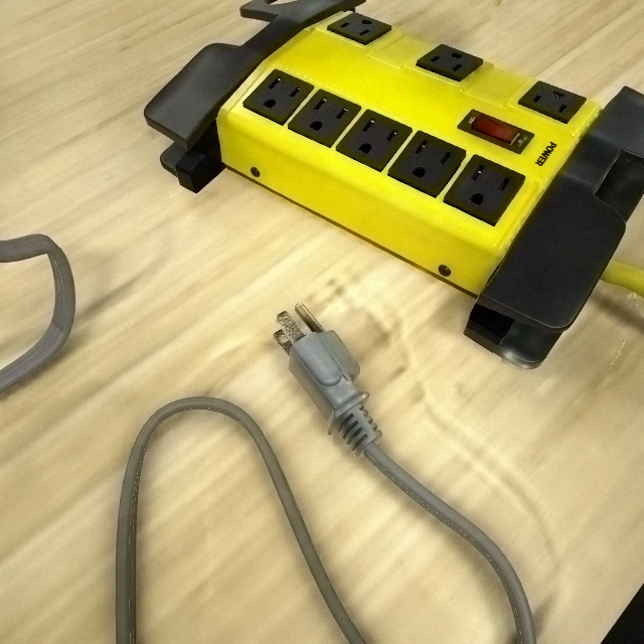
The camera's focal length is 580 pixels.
camera depth of the red rocker switch at (484, 124) ... 270 millimeters
true distance the grey power cord at (130, 510) to the yellow power strip at (382, 103) ... 215 millimeters
nearest pick (the yellow power strip at (382, 103), the grey power cord at (130, 510)) ... the grey power cord
the point at (292, 8) z-depth ... 326 millimeters
